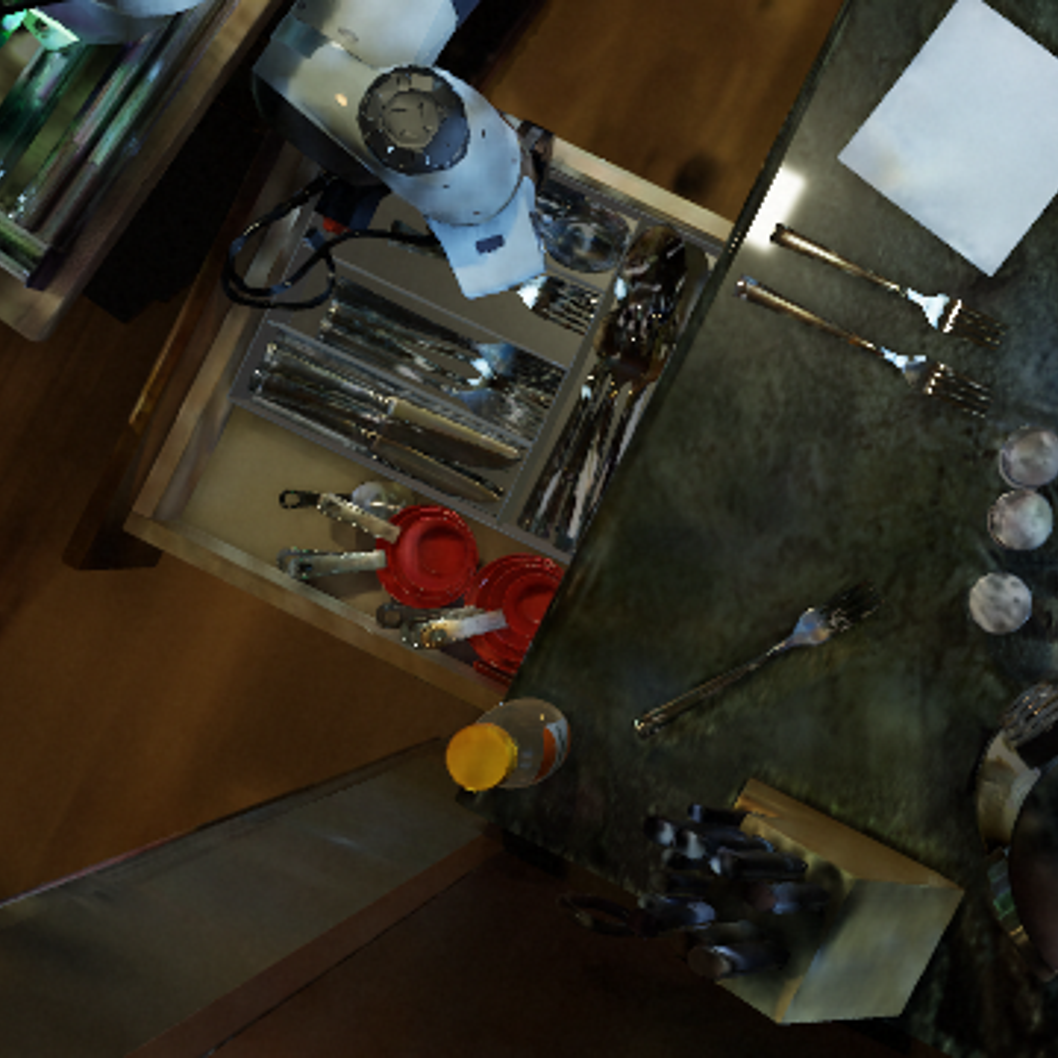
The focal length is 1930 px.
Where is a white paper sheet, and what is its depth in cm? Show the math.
Position in the image: (994, 89)
Edge pixels: (914, 218), (1042, 50)
Span in the image = √((1042 − 914)² + (218 − 50)²) = 211 px
True span ≈ 15.7 cm
Depth = focal length × true span / span in the image = 1930 × 15.7 / 211 = 143.6 cm
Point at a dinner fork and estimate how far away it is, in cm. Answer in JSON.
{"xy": [918, 377], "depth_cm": 144.7}
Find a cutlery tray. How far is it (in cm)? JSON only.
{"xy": [404, 277], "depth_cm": 162.4}
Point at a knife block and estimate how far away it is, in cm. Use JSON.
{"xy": [833, 891], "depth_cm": 123.1}
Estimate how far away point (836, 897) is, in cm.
122.9
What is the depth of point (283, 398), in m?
1.601
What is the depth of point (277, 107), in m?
1.276
